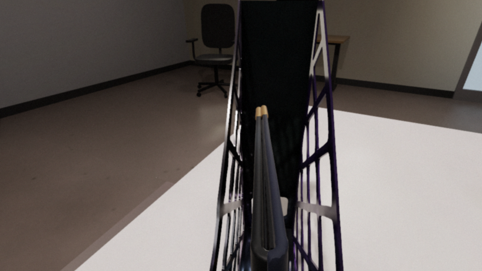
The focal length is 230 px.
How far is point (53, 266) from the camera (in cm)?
105.3
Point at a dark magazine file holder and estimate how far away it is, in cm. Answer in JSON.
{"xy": [283, 59], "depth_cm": 23.8}
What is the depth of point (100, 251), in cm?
31.3
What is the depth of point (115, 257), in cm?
30.5
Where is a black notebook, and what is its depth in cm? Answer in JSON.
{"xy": [266, 193], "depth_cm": 9.7}
